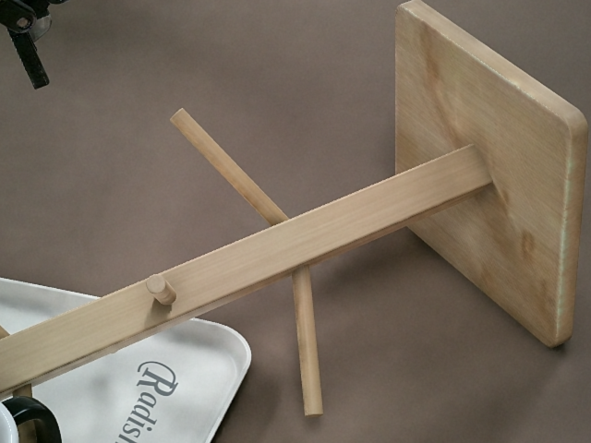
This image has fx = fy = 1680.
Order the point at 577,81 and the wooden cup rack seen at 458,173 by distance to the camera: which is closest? the wooden cup rack seen at 458,173
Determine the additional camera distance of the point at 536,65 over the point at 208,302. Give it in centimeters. 35.4 cm
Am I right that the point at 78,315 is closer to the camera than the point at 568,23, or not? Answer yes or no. yes
